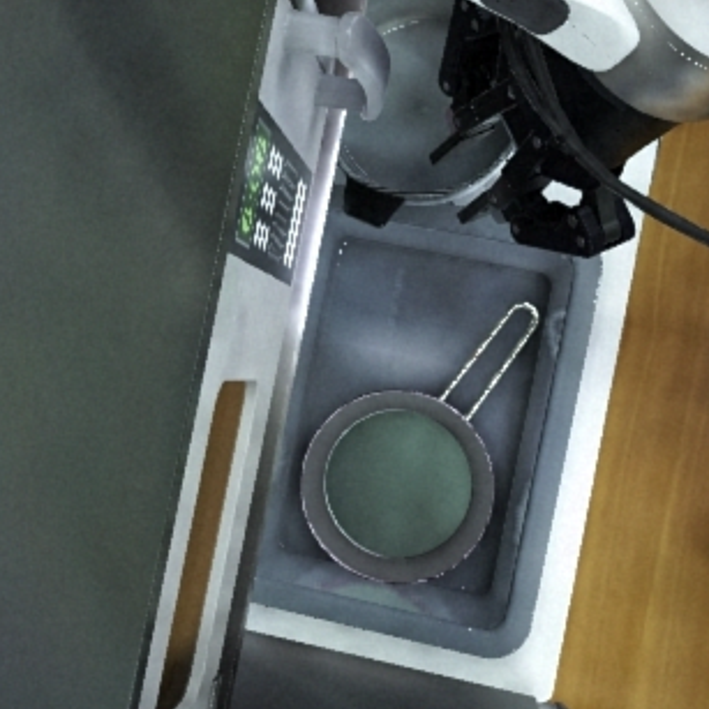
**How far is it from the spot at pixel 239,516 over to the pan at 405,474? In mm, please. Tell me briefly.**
About 304 mm.

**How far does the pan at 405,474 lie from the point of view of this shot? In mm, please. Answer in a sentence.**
The camera is 766 mm from the pan at 405,474.

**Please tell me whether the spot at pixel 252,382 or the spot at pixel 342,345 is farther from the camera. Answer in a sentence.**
I'd go with the spot at pixel 342,345.

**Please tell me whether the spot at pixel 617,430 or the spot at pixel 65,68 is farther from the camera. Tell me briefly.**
Probably the spot at pixel 617,430.

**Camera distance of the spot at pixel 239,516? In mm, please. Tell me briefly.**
Somewhere near 473 mm.

